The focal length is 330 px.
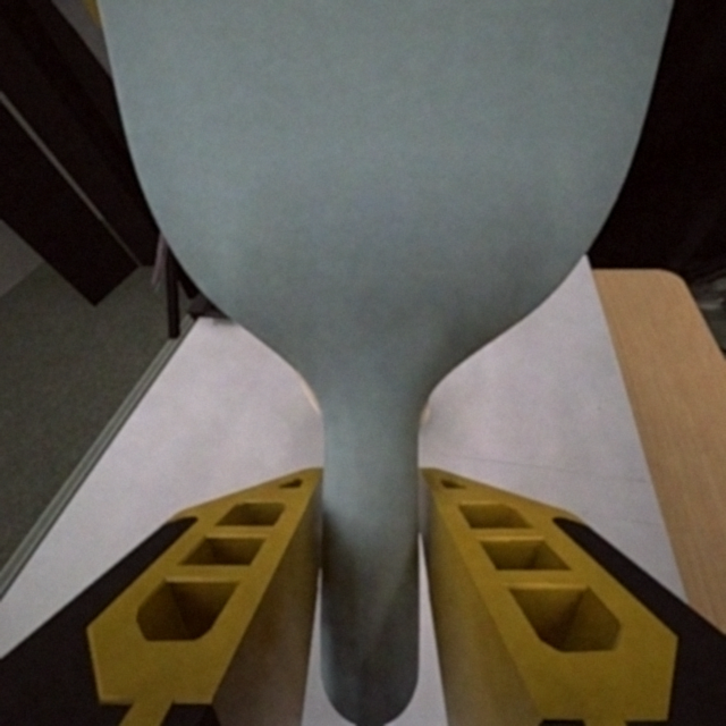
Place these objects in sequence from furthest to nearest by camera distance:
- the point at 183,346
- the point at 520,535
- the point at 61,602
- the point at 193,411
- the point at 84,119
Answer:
the point at 84,119 > the point at 183,346 > the point at 193,411 > the point at 61,602 > the point at 520,535

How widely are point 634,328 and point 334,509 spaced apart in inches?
16.45

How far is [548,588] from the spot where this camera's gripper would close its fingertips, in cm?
5.3

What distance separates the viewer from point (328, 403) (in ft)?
0.202

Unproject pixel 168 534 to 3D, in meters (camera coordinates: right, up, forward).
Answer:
(-0.034, -0.030, 0.059)

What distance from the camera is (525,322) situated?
36.3 centimetres

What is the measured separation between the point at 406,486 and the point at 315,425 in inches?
10.59

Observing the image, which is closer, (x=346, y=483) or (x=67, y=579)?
(x=346, y=483)

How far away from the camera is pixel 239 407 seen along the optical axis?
1.172ft

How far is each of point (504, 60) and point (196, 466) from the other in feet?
1.184

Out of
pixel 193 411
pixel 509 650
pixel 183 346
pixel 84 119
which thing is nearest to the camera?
pixel 509 650

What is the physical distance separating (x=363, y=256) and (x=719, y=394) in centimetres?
41.1

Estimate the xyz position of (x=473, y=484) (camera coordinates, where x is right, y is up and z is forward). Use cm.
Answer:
(2.5, -2.8, 7.7)

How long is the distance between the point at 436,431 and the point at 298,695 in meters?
0.252

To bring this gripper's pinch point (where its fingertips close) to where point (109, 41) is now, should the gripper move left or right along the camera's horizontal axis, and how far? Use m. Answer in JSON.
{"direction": "left", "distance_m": 0.034}

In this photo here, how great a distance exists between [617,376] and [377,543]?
0.330 metres

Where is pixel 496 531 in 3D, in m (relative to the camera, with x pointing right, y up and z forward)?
(0.023, -0.029, 0.058)

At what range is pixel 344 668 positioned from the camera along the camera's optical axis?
0.279ft

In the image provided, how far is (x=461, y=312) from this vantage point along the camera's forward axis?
5.0 centimetres

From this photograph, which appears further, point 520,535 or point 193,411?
point 193,411

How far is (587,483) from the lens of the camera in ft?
0.840

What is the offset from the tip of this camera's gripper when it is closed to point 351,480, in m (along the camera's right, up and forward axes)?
(-0.004, 0.010, -0.028)

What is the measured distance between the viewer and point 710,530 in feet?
0.792

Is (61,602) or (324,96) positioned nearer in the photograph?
(324,96)

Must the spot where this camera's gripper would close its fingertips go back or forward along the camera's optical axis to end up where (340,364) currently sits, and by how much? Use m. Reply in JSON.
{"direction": "back", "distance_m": 0.038}

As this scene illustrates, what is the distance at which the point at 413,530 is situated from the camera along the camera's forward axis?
7.4 cm

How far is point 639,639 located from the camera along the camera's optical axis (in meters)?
0.037
